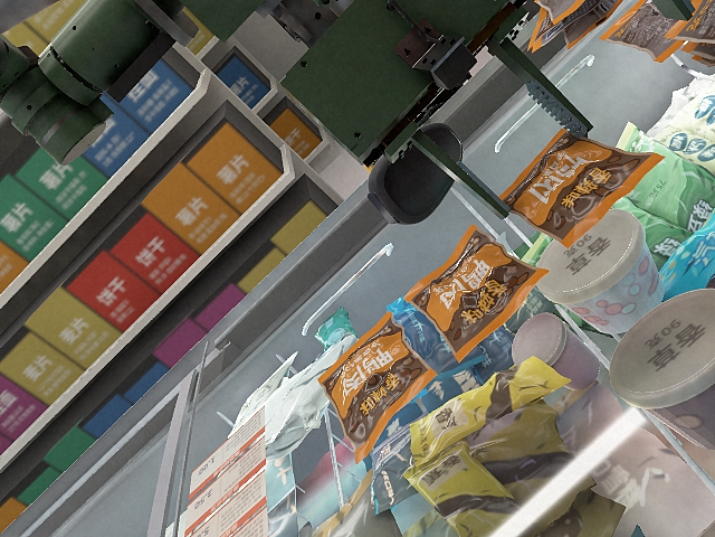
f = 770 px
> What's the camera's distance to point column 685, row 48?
19.2in
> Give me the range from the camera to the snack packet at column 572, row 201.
17.3in
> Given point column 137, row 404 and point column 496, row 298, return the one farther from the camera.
Point column 137, row 404
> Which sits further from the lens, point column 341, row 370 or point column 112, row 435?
Point column 112, row 435
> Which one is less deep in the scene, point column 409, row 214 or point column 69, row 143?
Point column 409, row 214
